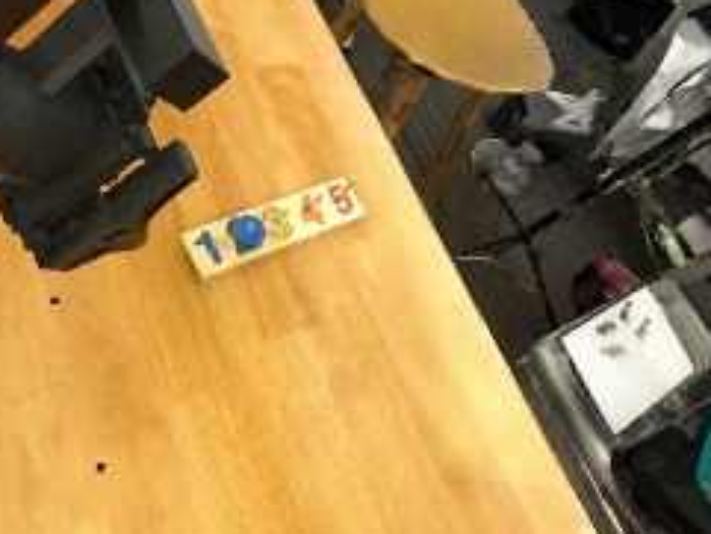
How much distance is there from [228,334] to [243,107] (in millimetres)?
295

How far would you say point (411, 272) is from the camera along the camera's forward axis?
2.074 feet

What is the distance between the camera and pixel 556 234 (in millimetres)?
1925

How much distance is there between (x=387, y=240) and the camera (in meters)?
0.638

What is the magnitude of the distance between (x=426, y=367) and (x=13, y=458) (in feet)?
1.338

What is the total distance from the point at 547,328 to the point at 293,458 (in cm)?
140.5

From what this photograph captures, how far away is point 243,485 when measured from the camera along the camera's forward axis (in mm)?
462

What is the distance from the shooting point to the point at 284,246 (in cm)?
56.9

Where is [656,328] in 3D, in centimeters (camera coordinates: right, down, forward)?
(62.9, 13.3, 116.8)

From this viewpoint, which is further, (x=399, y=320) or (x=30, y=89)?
(x=399, y=320)

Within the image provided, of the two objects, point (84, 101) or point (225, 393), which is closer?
point (84, 101)

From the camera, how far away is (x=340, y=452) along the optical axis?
1.674 feet

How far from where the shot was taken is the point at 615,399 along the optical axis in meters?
1.051

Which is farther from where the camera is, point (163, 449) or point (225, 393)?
point (225, 393)

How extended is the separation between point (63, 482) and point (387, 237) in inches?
16.67

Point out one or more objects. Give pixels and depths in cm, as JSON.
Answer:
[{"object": "wooden peg stand", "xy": [320, 216], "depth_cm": 59.8}]

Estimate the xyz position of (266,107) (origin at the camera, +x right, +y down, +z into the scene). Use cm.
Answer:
(-11.9, -20.3, 64.9)

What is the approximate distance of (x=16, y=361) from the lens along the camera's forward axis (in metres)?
0.427
